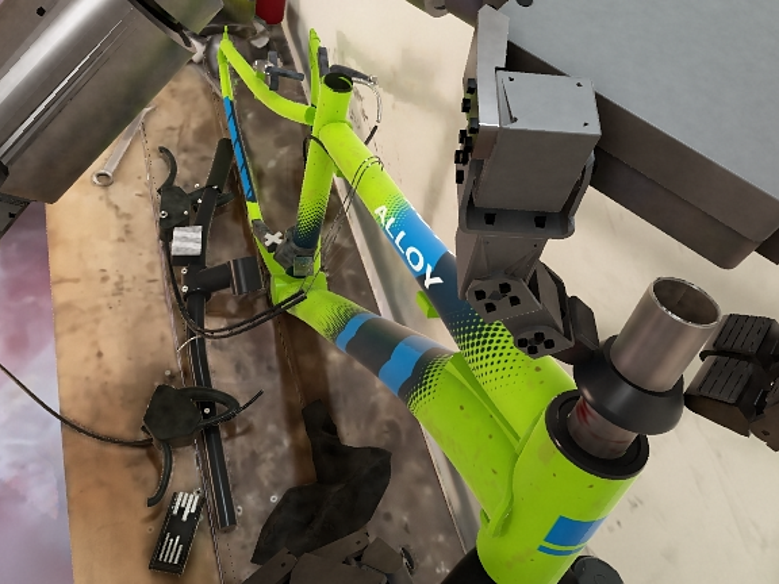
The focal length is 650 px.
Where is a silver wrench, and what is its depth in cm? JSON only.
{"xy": [115, 161], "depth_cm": 99.4}
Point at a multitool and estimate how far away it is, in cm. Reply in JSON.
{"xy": [172, 549], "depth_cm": 71.6}
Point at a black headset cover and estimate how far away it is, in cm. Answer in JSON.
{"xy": [651, 411], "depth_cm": 25.8}
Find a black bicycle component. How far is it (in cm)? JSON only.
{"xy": [168, 407], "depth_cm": 76.5}
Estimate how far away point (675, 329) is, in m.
0.239
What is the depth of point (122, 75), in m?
0.296
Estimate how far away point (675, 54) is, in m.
0.194
